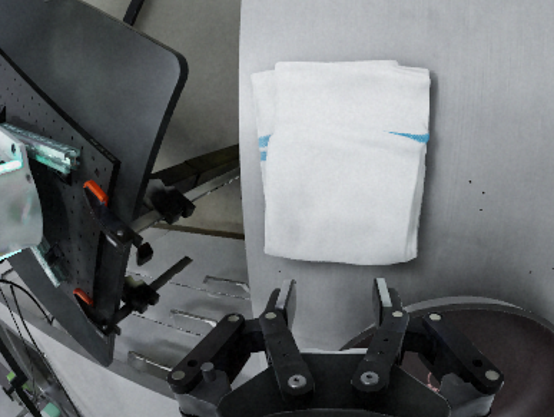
Seen from the camera, the white cloth @ column 341, row 181 lies at a depth of 28 cm.
Seen from the camera, point column 392, row 174 lies at a depth of 27 cm.
Seen from the camera, point column 215, row 337 lies at a depth of 14 cm.
Seen from the camera, point column 73, row 199 lies at a depth of 40 cm.
Seen from the camera, point column 272, row 318 lies at a depth of 16 cm.
Seen from the camera, point column 53, row 275 lies at a depth of 44 cm.
From the viewpoint of this photo, point column 80, row 72 is 34 cm away.
The actual distance between the white cloth @ column 341, row 181 and point column 27, row 271 is close to 69 cm.
